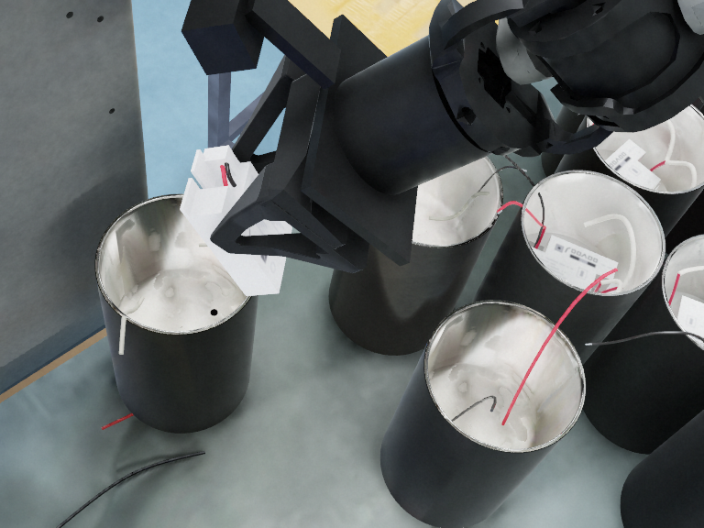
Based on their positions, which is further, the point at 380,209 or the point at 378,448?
the point at 378,448

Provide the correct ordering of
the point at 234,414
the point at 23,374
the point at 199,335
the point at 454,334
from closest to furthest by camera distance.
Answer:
the point at 199,335
the point at 454,334
the point at 234,414
the point at 23,374

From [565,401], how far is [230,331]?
8.04 inches

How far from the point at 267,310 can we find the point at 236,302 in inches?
3.20

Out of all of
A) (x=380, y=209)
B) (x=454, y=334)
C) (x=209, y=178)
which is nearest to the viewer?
(x=380, y=209)

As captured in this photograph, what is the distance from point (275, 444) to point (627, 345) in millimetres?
250

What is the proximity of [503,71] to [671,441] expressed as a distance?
32.8 centimetres

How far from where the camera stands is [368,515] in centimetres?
64.9

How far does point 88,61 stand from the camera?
0.53m

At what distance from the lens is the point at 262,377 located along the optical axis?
690 mm

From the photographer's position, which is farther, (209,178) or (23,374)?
(23,374)

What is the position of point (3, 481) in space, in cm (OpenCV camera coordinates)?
(-23.1, 14.4, 62.7)

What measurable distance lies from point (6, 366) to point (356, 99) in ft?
1.39

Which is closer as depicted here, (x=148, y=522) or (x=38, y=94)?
(x=38, y=94)

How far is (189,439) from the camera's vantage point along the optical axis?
659mm

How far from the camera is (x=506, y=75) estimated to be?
402mm

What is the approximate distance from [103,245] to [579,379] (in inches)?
11.30

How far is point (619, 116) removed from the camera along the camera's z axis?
1.169 ft

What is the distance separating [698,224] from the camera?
74.9cm

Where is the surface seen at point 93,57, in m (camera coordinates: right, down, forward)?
(-0.143, -0.115, 0.526)

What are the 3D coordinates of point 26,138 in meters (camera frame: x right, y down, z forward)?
(-0.184, -0.071, 0.535)

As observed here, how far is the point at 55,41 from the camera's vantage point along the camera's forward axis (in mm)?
496

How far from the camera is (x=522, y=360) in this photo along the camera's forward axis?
1.994ft
